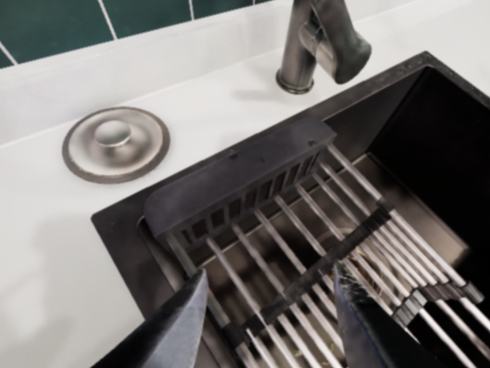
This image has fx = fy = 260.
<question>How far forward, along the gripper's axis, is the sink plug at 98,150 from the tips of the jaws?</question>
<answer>14.4 centimetres</answer>
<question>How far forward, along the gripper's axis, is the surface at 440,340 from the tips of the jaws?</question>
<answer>18.0 centimetres</answer>
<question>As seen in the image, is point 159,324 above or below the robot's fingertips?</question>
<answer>below</answer>
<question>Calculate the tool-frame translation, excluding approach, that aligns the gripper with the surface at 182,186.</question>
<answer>left 8.3 centimetres / down 1.9 centimetres</answer>
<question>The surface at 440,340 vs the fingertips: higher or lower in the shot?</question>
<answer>lower</answer>
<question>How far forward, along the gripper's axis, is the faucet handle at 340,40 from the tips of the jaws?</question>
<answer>15.7 centimetres</answer>
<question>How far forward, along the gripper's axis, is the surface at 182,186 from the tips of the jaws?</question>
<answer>12.9 centimetres</answer>
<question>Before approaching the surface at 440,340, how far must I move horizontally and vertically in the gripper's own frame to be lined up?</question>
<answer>right 26.0 centimetres / down 31.5 centimetres</answer>
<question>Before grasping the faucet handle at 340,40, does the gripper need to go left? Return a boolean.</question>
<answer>false</answer>
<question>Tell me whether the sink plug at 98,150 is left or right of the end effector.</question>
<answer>left</answer>
